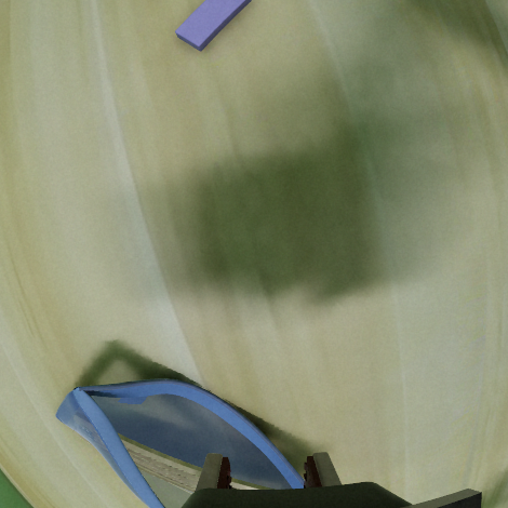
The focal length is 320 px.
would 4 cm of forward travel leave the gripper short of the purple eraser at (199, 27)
yes
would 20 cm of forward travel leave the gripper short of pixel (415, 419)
no
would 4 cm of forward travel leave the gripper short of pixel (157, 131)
yes
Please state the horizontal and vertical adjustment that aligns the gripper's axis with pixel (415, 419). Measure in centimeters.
It's 13.2 cm right and 6.0 cm down.
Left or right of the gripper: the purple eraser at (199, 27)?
I'm going with left.
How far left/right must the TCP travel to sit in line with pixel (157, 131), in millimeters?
Roughly 66 mm left.
